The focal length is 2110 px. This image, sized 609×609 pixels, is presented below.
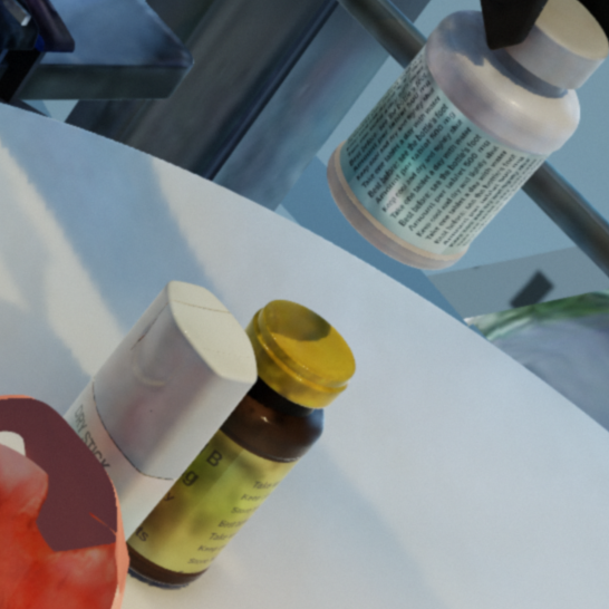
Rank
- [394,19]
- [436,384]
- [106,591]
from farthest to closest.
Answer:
[394,19], [436,384], [106,591]

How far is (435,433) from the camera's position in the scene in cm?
98.0

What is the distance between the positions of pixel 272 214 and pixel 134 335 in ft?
1.205

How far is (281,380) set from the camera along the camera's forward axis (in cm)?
72.1

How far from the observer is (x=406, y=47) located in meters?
1.825

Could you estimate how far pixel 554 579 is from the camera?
3.105 feet

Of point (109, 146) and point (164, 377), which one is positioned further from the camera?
point (109, 146)

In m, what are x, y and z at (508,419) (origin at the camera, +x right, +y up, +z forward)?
(0.100, -0.057, 1.035)

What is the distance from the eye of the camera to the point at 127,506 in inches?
26.96

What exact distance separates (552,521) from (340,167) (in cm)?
34.3

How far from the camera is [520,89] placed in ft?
2.155

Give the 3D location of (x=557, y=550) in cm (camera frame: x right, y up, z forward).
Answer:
(11.6, -11.3, 96.8)

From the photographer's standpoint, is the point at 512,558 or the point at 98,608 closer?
the point at 98,608

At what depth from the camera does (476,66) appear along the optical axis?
2.148 feet

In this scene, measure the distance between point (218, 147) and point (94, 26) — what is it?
910 millimetres

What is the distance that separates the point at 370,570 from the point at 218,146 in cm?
127.1

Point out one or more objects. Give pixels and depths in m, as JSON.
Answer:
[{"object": "white bottle", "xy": [503, 125], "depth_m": 0.655}]

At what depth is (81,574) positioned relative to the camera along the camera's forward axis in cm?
65.6
